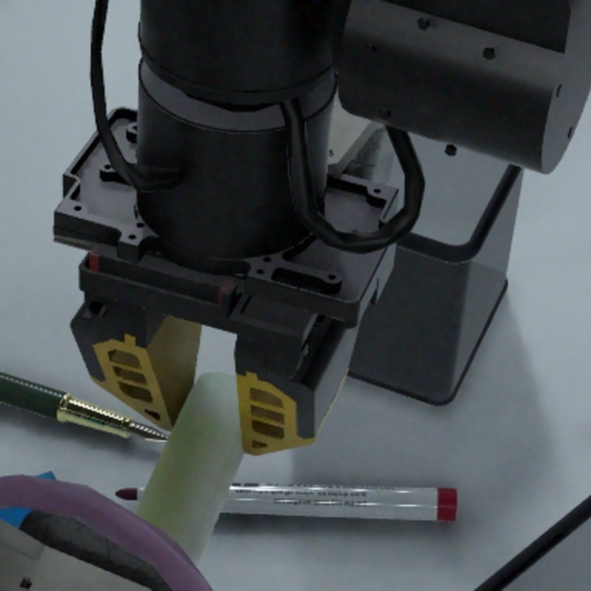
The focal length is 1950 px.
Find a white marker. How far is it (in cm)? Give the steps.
Location: (243, 500)
Edges: (338, 517), (339, 485)
Apparent size = √((339 − 338)² + (517 − 485)²) = 32 px
Real size ≈ 1.2 cm
Depth = focal length × real size / apparent size = 1950 × 1.2 / 32 = 73.1 cm
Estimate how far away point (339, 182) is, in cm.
60.6
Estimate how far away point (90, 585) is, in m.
0.457
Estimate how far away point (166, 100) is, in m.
0.550
